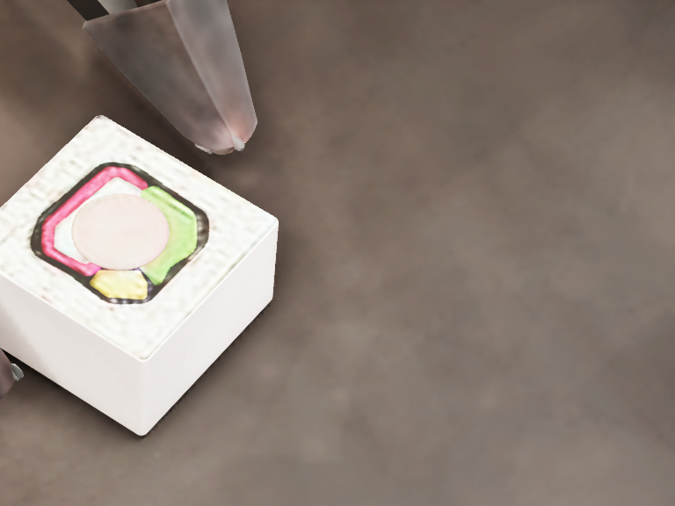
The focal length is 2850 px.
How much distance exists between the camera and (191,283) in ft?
1.492

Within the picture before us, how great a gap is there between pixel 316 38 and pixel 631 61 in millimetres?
58

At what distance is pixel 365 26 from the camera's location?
52.0 cm

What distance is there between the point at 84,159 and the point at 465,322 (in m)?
0.070

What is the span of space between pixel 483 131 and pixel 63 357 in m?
0.093

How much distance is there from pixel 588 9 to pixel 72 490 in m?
0.141

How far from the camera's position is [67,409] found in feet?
1.525

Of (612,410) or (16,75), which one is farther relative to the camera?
(16,75)

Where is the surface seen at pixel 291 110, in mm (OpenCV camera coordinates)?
(-8, -25, 507)

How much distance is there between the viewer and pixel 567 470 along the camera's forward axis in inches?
18.24

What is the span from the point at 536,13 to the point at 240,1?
2.15 inches

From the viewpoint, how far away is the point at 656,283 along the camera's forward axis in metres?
0.488

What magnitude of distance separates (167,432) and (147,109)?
0.069m

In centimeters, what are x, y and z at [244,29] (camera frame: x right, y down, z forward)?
(-1.7, -4.1, 51.8)

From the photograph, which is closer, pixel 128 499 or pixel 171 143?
pixel 128 499

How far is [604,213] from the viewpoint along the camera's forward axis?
0.497 m

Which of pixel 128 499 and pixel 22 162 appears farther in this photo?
pixel 22 162

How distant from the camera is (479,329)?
480 millimetres

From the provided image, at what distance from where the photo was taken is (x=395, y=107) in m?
0.509

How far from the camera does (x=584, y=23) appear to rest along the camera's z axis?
1.720ft

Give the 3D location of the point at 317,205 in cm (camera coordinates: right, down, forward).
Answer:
(-0.3, -0.8, 49.4)
